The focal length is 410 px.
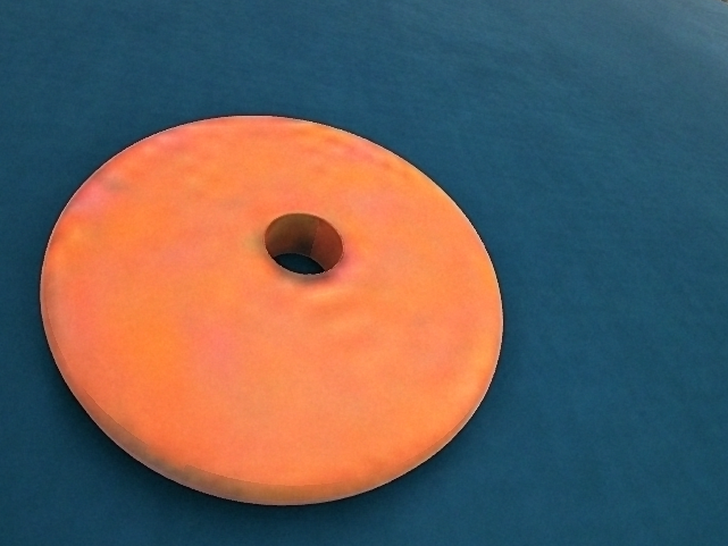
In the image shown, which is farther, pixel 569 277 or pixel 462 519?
pixel 569 277

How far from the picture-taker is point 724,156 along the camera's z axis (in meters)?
0.206

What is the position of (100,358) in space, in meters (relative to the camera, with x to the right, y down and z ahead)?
(-0.037, 0.012, 0.055)

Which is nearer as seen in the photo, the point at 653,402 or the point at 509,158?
the point at 653,402

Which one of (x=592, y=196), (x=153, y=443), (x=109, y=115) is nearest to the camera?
(x=153, y=443)

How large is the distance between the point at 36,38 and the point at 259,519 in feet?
0.473

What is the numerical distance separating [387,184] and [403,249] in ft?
0.065

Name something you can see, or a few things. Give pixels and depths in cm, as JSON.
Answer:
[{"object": "orange disc", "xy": [249, 366], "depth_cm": 6.1}]

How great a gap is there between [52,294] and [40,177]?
4.5cm

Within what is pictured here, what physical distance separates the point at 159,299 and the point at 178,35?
117 millimetres

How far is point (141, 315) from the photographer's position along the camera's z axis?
61 millimetres

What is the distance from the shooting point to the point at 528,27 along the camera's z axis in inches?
9.70

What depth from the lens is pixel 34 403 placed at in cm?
6.2

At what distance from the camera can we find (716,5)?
0.486 metres

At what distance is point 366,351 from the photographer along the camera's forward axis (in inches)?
2.69

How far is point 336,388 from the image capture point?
6.3 centimetres

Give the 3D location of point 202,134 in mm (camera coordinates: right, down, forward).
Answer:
(-36, -31, 89)

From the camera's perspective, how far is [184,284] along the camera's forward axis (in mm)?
66
